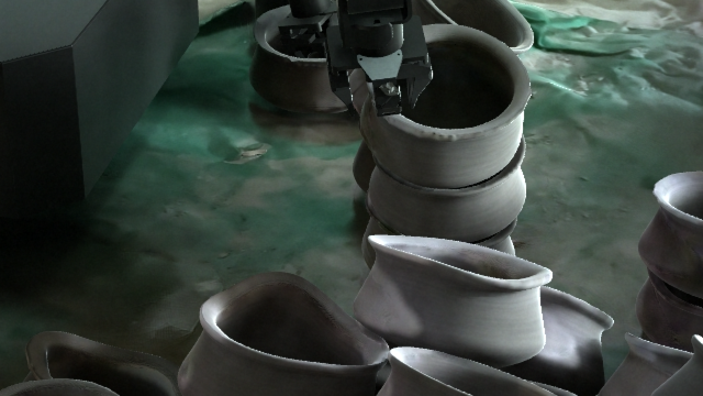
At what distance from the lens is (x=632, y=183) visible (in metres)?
2.198

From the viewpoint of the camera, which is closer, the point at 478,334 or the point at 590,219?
the point at 478,334

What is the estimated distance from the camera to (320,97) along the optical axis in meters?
2.277

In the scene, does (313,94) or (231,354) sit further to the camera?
(313,94)

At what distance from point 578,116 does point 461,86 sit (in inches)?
17.33

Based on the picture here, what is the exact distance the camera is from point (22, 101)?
1.922 m

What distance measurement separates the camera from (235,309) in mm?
1547

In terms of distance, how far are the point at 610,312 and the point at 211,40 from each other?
0.875 meters

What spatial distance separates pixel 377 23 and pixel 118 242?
1.659 feet

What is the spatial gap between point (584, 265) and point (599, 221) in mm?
106

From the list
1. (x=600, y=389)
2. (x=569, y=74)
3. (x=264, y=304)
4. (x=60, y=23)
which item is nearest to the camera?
(x=264, y=304)

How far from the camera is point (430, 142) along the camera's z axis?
5.888 ft

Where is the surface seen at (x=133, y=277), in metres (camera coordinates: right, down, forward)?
(-0.259, 0.095, 1.980)

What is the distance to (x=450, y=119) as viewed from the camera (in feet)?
6.320

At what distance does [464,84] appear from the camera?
6.347ft

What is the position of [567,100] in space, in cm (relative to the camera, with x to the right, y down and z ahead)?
(30.6, -13.8, 236.1)

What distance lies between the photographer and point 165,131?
2.285 metres
